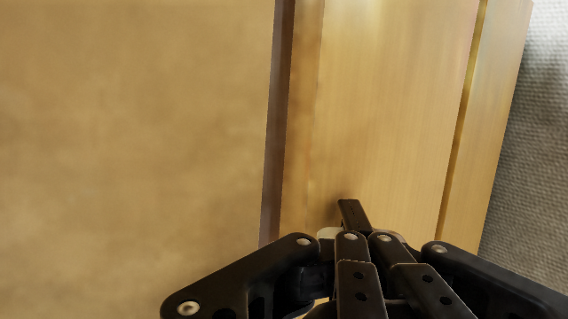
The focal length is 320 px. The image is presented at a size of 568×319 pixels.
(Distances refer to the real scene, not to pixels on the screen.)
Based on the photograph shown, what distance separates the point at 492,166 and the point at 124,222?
1.525 feet

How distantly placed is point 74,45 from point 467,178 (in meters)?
0.370

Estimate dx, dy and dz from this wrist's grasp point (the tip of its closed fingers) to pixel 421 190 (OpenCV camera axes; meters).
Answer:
(0.077, -0.005, 0.088)

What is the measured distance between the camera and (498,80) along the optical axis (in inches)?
13.99

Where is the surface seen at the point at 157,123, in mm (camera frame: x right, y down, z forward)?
(-37, -11, 95)

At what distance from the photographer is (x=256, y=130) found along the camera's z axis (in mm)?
126

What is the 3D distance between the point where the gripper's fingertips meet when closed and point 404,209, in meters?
0.090

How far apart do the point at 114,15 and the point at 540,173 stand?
1.856 ft

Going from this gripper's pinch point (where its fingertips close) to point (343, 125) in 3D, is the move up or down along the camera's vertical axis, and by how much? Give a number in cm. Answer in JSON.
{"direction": "up", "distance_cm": 4.6}

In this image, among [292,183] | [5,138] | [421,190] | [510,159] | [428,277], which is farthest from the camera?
[510,159]

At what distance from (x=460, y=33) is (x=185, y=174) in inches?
9.42

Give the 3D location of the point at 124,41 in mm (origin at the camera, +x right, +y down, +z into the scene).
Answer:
(-41, -31, 84)

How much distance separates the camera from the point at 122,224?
94mm

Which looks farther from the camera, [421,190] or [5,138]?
[421,190]

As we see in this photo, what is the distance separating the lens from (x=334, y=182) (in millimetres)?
162

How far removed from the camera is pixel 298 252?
0.109m

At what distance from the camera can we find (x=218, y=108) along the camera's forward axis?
11.0 cm

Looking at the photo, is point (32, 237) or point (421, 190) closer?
point (32, 237)

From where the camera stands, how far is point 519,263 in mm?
496

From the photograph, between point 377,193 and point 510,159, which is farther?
point 510,159

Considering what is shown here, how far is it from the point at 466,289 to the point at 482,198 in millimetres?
371

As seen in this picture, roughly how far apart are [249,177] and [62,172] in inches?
2.52

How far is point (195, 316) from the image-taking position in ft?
0.260

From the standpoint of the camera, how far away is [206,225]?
11.7 centimetres

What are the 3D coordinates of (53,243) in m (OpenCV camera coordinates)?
(-0.059, 0.021, 0.082)

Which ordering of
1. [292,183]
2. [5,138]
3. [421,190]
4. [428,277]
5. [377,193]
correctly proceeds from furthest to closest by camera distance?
1. [421,190]
2. [377,193]
3. [292,183]
4. [428,277]
5. [5,138]

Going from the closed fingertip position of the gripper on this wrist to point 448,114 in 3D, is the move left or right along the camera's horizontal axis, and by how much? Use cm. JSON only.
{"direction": "right", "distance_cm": 10.3}
